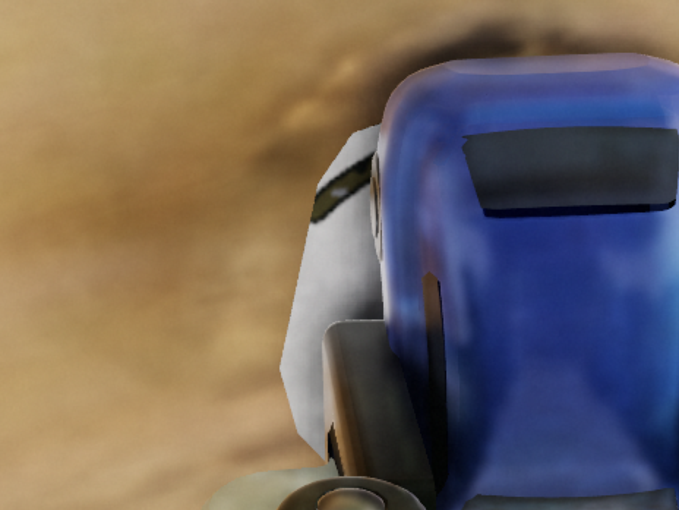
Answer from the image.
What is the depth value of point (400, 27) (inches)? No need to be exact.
6 inches
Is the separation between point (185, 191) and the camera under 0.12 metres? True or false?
false
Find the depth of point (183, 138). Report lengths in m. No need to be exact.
0.16 metres
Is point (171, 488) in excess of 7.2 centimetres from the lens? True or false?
true
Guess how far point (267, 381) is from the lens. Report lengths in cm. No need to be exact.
17 centimetres
